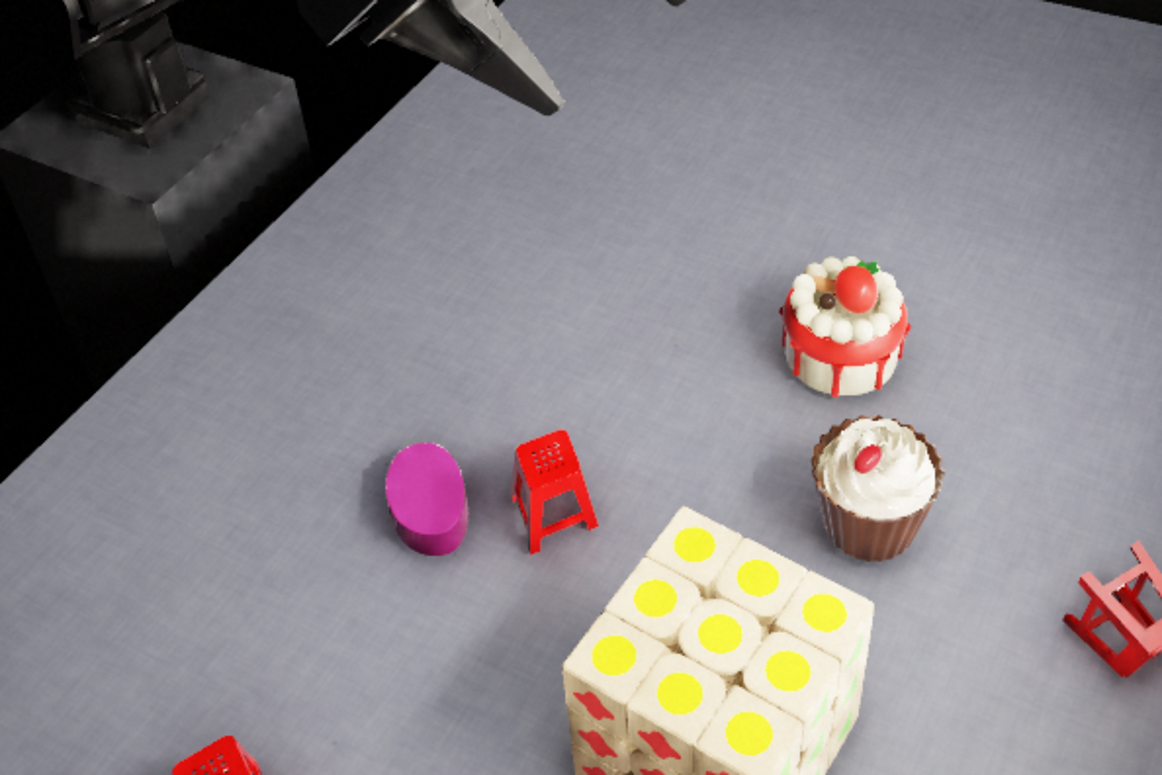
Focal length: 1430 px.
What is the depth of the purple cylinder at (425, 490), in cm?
72.1
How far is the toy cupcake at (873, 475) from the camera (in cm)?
67.4
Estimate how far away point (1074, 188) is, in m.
0.843
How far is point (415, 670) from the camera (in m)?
0.627
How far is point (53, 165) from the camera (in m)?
0.899
